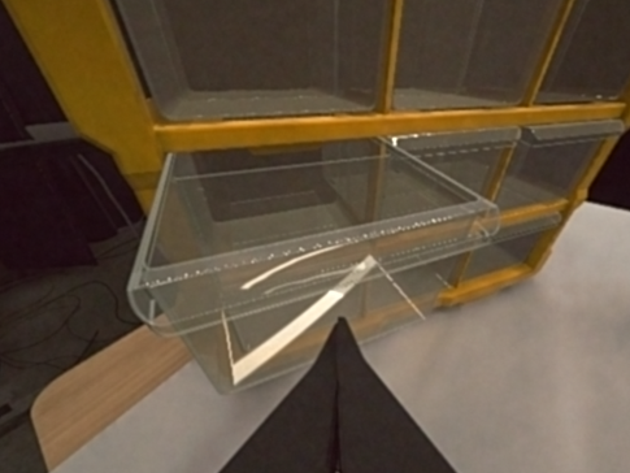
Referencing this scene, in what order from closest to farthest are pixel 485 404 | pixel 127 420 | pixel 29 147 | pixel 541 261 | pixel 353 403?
pixel 353 403 < pixel 485 404 < pixel 127 420 < pixel 541 261 < pixel 29 147

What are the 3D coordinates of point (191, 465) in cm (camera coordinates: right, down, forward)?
(-8.2, 16.4, 19.1)

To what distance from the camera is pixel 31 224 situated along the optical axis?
125.4cm

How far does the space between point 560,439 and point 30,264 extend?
1.90 meters

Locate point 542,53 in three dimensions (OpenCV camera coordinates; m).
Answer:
(0.158, -0.124, 0.151)

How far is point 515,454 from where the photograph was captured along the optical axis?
0.17 meters

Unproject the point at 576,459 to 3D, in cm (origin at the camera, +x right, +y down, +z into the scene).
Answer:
(19.8, 16.6, 16.0)

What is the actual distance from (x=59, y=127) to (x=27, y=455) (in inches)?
38.09

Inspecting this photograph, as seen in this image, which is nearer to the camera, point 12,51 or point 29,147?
point 29,147

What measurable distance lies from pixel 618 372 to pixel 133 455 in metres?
0.42

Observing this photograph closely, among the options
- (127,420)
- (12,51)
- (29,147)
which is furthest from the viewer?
(12,51)

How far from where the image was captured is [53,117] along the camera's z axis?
1406mm

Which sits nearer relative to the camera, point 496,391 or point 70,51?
point 70,51

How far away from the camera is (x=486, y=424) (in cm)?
18.5

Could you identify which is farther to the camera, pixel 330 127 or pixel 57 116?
pixel 57 116

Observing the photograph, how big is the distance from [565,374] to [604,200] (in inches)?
62.48

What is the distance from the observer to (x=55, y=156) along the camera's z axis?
711mm

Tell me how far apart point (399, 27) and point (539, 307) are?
0.34m

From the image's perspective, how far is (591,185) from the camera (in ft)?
3.65

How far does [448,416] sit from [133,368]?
30.6cm

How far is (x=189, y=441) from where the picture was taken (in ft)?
0.67

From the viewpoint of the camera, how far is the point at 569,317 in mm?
253

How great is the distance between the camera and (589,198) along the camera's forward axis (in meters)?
1.13
